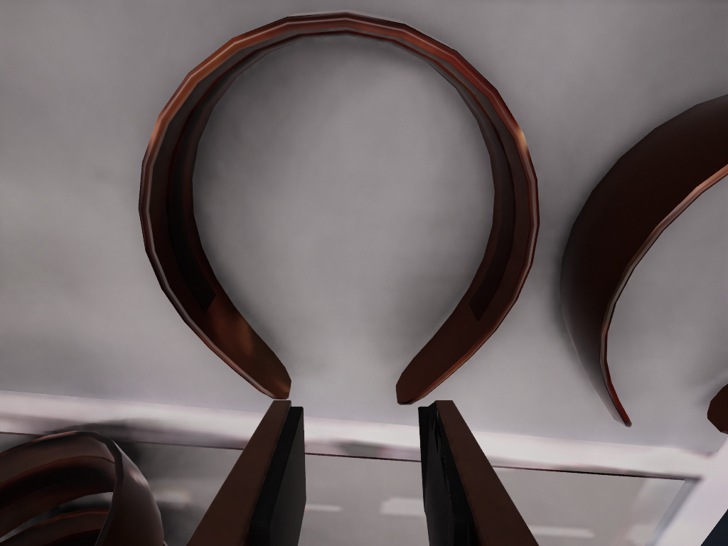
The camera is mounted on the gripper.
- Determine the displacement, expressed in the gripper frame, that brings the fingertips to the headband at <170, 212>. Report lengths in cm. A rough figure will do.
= left 7, then up 5, then forward 6
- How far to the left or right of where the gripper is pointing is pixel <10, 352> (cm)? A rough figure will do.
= left 17
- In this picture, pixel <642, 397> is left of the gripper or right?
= right
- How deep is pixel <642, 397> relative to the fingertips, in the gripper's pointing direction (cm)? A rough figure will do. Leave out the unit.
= 11
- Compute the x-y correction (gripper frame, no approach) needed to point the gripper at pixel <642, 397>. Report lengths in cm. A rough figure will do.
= right 15, then down 4
